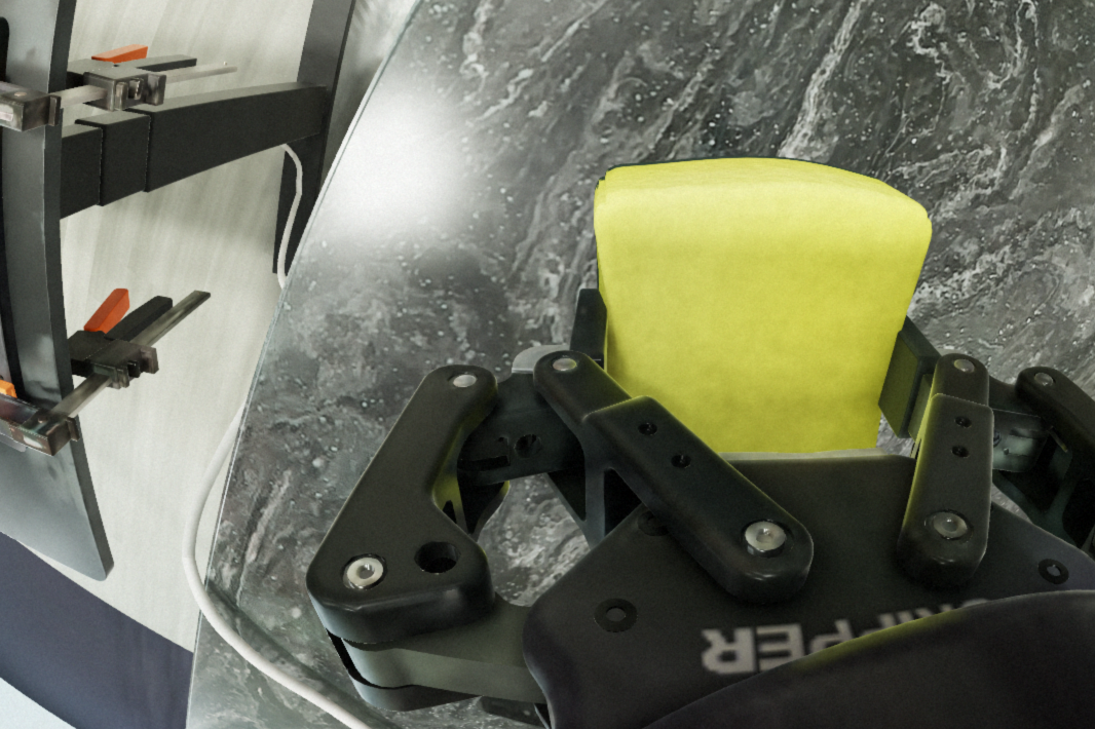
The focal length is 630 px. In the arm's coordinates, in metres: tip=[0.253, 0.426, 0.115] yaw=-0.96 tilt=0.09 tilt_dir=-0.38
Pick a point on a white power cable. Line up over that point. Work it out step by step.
White power cable: pixel (216, 617)
Spot straight below the gripper: (692, 246)
Gap right in the image ≈ -0.253 m
Gap up in the image ≈ -0.201 m
Image right, in the arm's axes = (cos(yaw), sin(yaw)) = (cos(-0.96), sin(-0.96)) = (0.574, -0.819)
Image up, in the arm's axes = (-sin(yaw), cos(yaw)) = (0.819, 0.574)
Move = gap right * image right + gap up * image up = -0.253 * (0.574, -0.819) + (-0.201) * (0.819, 0.574) = (-0.310, 0.092) m
New position = tip + move = (0.253, 0.426) + (-0.310, 0.092) = (-0.057, 0.518) m
Length of the move = sqrt((-0.310)^2 + 0.092^2) = 0.323 m
Lined up already (within 0.02 m)? 0.323 >= 0.02, so no
